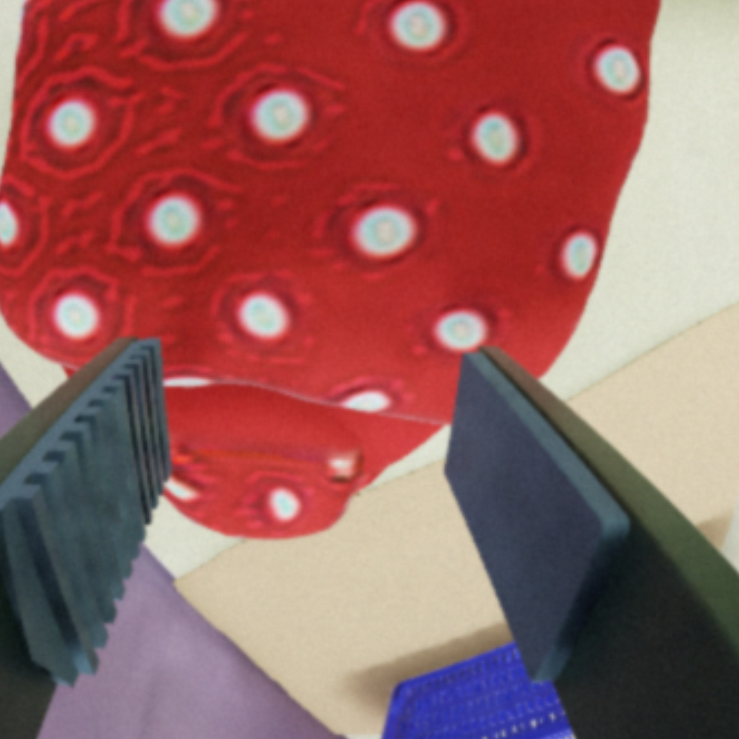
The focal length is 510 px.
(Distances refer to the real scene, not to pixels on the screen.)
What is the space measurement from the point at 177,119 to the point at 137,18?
23 mm

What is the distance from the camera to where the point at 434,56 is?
0.087m

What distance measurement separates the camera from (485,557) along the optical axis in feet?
0.214

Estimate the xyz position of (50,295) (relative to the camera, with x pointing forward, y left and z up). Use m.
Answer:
(0.097, 0.070, 0.018)

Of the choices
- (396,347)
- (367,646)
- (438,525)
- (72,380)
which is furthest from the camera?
(367,646)

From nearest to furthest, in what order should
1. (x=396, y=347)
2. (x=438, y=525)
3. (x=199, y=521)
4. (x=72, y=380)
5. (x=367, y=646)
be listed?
1. (x=72, y=380)
2. (x=396, y=347)
3. (x=199, y=521)
4. (x=438, y=525)
5. (x=367, y=646)

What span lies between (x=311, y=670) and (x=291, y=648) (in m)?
0.043

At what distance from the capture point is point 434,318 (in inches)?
4.41

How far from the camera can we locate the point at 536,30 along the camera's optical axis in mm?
83

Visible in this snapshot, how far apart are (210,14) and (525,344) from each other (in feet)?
0.317

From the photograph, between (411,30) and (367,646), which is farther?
(367,646)

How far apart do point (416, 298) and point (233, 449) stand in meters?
0.064

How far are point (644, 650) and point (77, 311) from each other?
115 millimetres

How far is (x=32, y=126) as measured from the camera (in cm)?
8.4

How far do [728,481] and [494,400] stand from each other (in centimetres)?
36.3

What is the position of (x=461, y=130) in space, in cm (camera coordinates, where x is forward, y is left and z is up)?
(9.4, -1.9, 4.8)

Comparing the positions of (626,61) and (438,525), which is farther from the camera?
(438,525)

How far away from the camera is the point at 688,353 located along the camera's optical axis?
253 millimetres

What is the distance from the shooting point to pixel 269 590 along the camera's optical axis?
314 mm

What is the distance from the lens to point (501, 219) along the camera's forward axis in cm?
10.1

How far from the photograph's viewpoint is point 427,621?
1.153ft

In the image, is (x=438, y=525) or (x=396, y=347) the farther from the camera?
(x=438, y=525)

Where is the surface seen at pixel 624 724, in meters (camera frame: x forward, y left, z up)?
(0.034, -0.023, -0.030)
